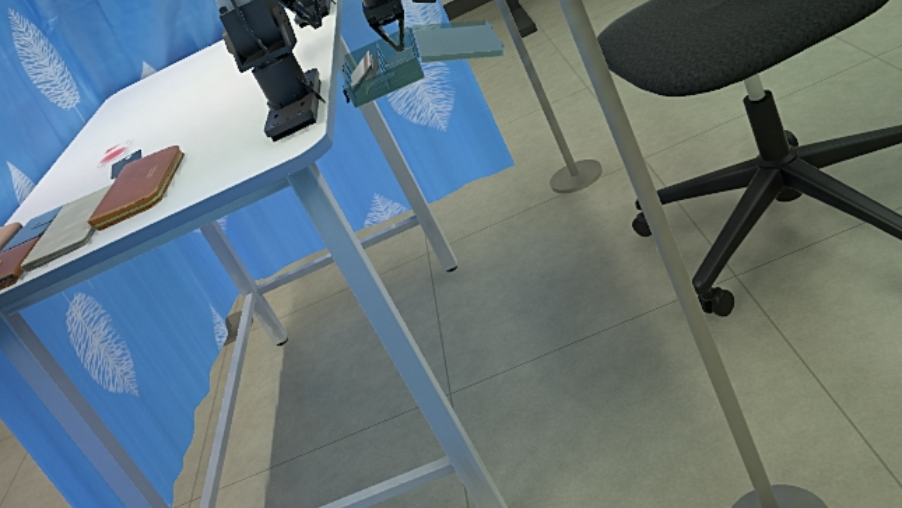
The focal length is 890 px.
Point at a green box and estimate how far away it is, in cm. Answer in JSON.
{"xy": [383, 83], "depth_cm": 143.8}
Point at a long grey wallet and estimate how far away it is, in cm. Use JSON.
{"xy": [62, 230], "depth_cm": 122.0}
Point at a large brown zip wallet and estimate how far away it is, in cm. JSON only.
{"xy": [144, 193], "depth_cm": 117.4}
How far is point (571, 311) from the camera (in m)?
1.847
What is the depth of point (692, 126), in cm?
228.4
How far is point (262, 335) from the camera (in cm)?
236.8
